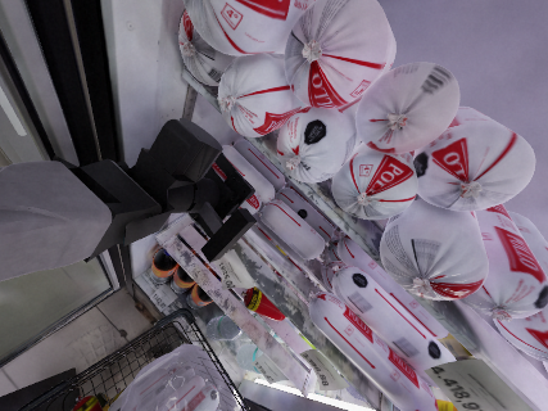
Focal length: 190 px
How far does the long white sausage at (351, 280) lie from the point of view of this shot? Tell me briefly.
Answer:
Its depth is about 373 mm.
Would you say pixel (543, 257) or the large white sausage at (385, 121) is farther from the camera? Tell me briefly.
Answer:
Probably pixel (543, 257).
Let me know the depth of pixel (356, 91). Tell me briefly.
Answer:
I'd say 157 mm.
